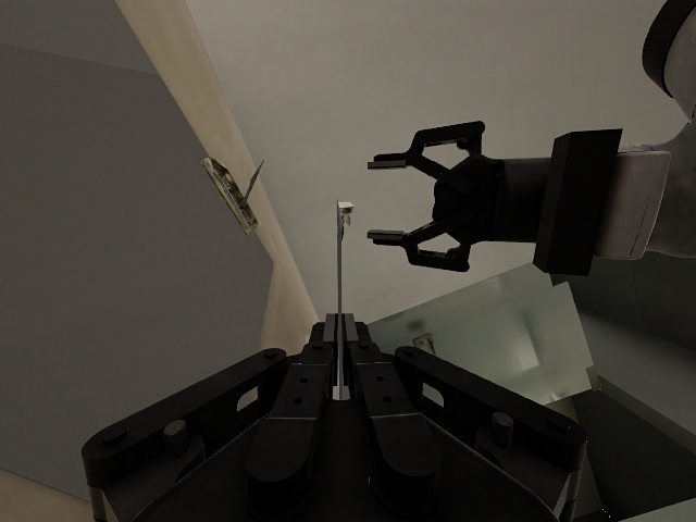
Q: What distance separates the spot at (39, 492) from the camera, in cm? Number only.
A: 9.2
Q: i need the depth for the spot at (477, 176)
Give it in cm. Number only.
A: 24.1
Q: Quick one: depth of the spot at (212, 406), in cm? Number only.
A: 8.0
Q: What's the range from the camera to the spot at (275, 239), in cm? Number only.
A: 47.5
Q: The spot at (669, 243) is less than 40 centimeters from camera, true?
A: Yep.
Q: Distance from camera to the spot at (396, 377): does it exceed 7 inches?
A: Nope.
